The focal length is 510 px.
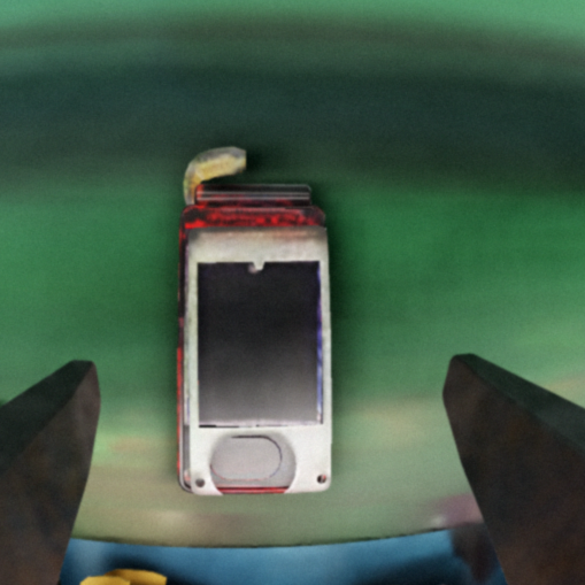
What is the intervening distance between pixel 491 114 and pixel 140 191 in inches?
6.10

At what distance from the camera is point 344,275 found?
0.20m

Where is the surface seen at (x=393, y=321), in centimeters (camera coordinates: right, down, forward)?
(3.9, 1.2, 19.7)

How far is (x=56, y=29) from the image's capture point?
18.6 cm

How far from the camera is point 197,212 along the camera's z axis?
0.589 ft

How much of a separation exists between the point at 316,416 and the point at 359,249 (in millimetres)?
65

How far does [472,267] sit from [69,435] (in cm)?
17.2

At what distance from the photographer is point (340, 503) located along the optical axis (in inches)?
7.51

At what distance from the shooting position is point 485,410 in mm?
81

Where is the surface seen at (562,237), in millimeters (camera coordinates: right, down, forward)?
(122, -21, 209)

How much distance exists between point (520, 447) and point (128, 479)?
0.15 m

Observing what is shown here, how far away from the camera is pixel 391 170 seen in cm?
20.0

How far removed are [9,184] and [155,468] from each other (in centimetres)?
12.6

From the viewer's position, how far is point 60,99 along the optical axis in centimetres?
18.5

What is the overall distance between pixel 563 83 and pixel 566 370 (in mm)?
136

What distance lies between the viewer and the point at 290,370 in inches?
7.13

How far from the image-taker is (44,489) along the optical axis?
62 mm

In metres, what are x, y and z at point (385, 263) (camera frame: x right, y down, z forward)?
(0.036, -0.011, 0.198)
